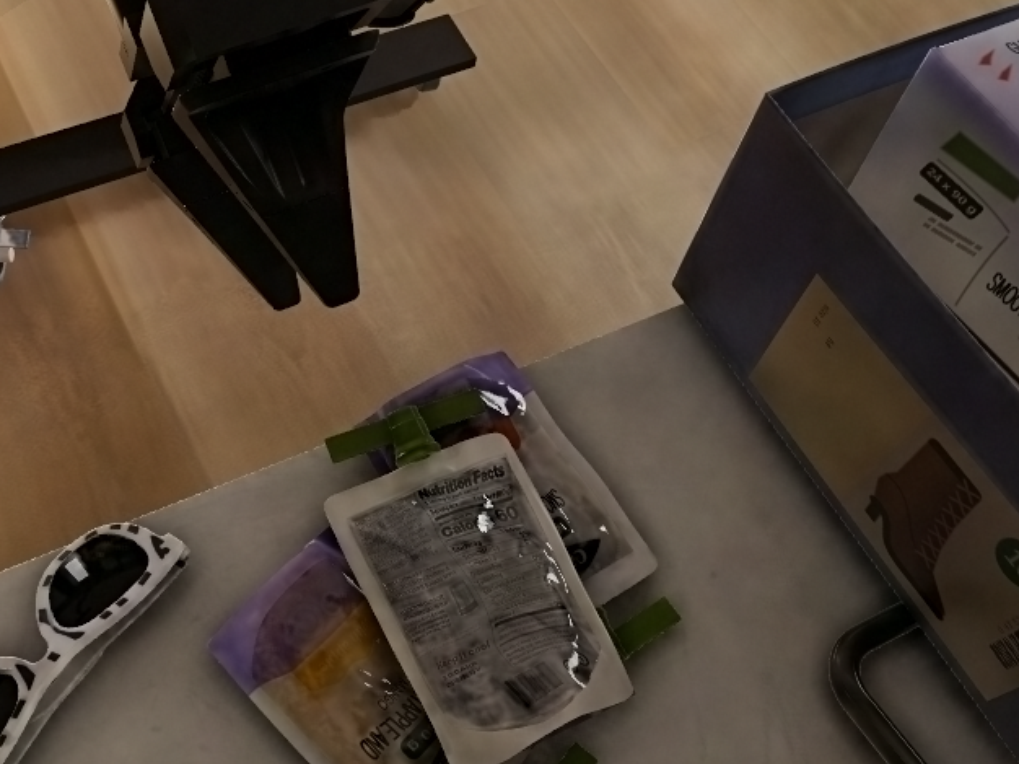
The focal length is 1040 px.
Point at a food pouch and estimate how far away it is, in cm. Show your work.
Position in the image: (459, 513)
Edge pixels: (388, 415), (548, 739)
Size in the image = √((548 − 388)² + (739 − 415)²) = 361 px
Actual size ≈ 13.0 cm
Depth = focal length × actual size / size in the image = 1040 × 13.0 / 361 = 37.5 cm
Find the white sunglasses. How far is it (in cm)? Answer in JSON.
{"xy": [82, 621], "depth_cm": 37.0}
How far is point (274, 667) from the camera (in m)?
0.37
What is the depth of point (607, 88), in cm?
132.2
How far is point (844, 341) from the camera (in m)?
0.39
